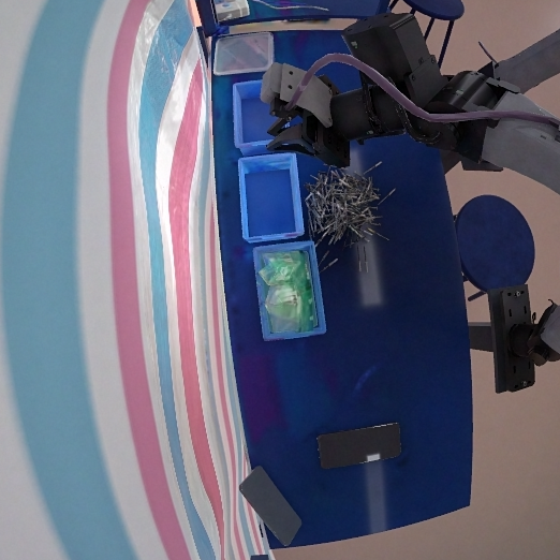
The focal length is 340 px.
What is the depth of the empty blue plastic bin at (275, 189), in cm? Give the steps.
Real span ≈ 9.8 cm
Edges: (240, 200), (300, 194)
Span in the image = √((300 − 240)² + (200 − 194)²) = 60 px
Depth = focal length × real span ÷ span in the image = 340 × 9.8 ÷ 60 = 55.5 cm
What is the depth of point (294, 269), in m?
0.526
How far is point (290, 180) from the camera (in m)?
0.580
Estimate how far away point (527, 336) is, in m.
0.504
